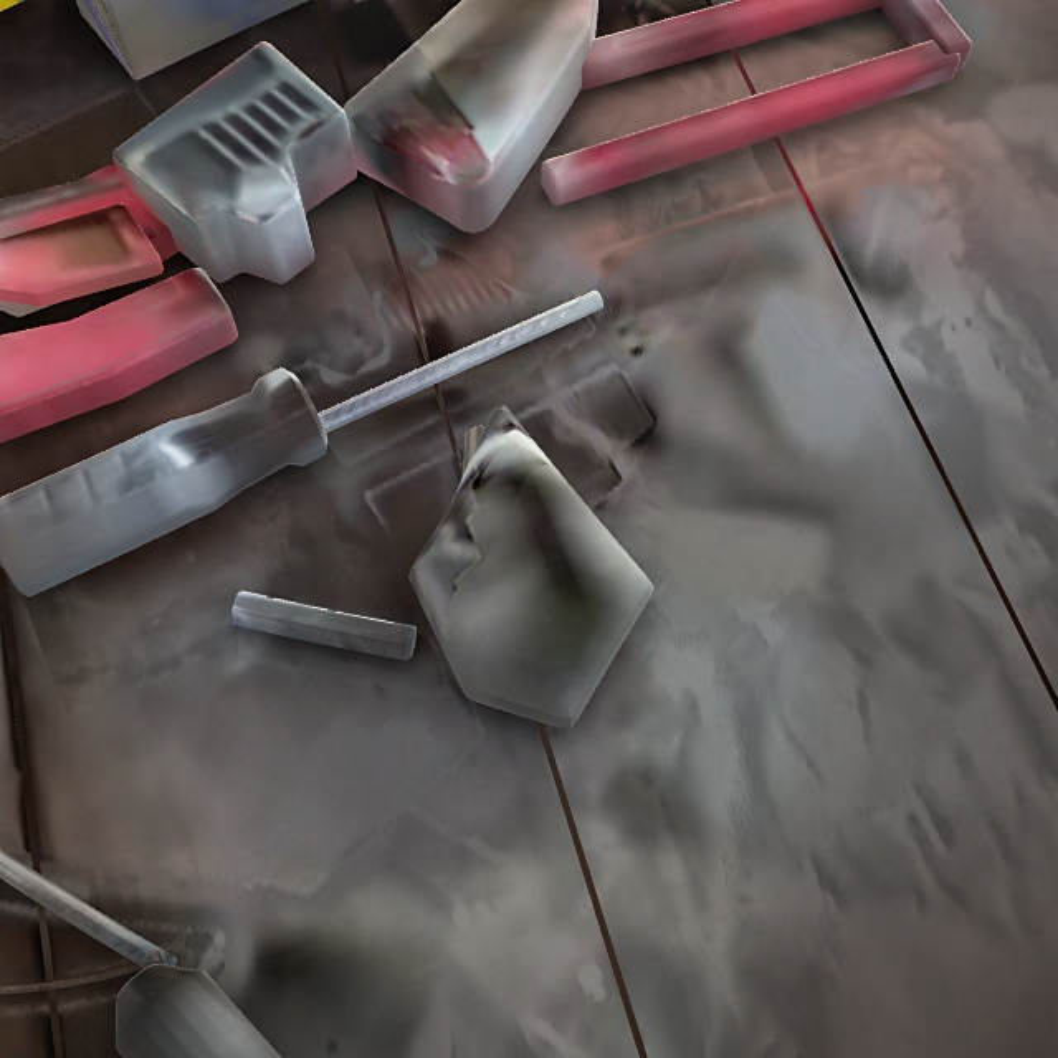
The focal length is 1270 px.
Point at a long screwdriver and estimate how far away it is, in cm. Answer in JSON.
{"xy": [179, 1029], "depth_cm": 33.7}
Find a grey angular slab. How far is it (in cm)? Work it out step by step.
Pixel: (526, 643)
Opposite edges: (440, 643), (595, 514)
Span in the image = sqrt((595 - 440)^2 + (643 - 514)^2) = 202 px
True span ≈ 6.6 cm
Distance = focal length * true span / span in the image = 1270 * 6.6 / 202 = 41.5 cm
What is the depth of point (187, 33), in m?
0.524
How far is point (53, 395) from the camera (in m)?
0.440
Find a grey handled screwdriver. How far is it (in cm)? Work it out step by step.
Pixel: (152, 500)
Opposite edges: (273, 372), (314, 460)
Span in the image = sqrt((314 - 273)^2 + (460 - 372)^2) = 97 px
True span ≈ 3.2 cm
Distance = focal length * true span / span in the image = 1270 * 3.2 / 97 = 41.9 cm
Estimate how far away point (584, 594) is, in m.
0.401
